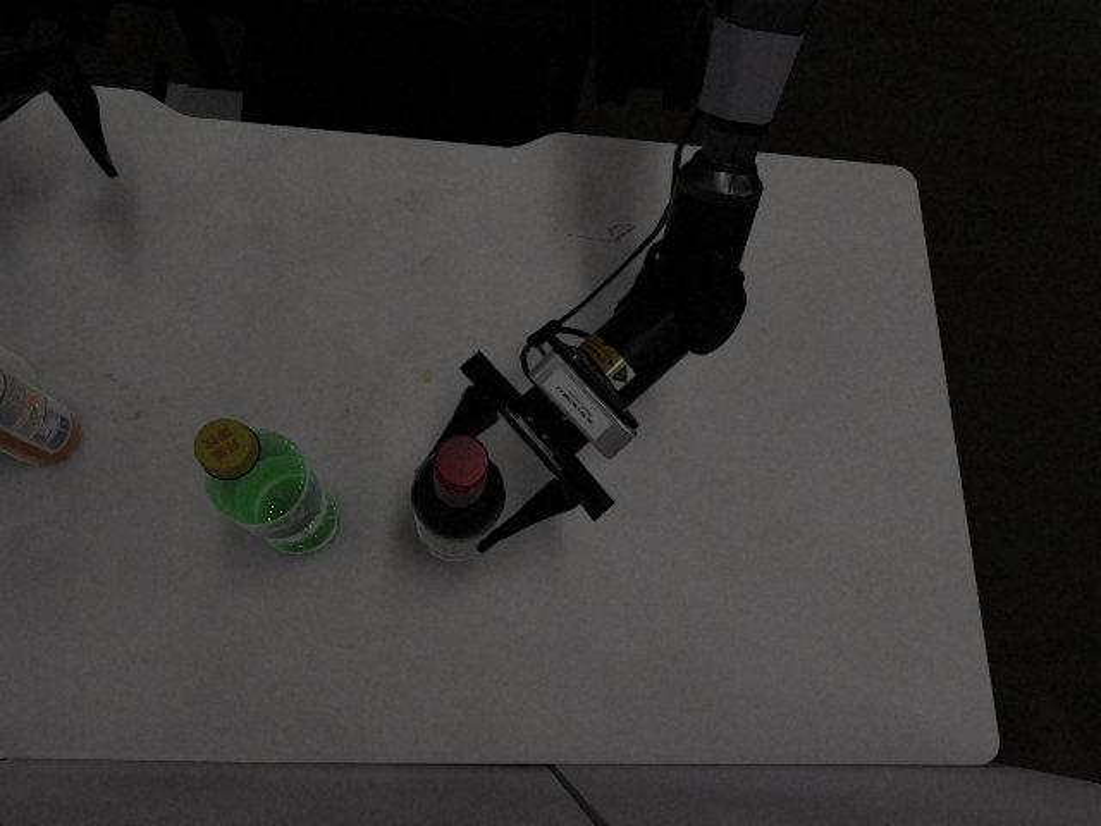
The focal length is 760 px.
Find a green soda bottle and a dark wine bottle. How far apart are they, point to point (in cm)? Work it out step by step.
Green soda bottle: pixel (269, 498), depth ≈ 45.8 cm
Dark wine bottle: pixel (439, 520), depth ≈ 46.7 cm
Gap in the image plane ≈ 10.2 cm
Depth gap = 46.7 − 45.8 = 0.9 cm
Straight-line distance = √(gap in the image plane² + depth gap²) = √(10.2² + 0.9²) = 10.2 cm
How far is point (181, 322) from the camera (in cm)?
67.7
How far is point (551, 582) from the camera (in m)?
0.65
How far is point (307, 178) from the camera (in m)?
0.74
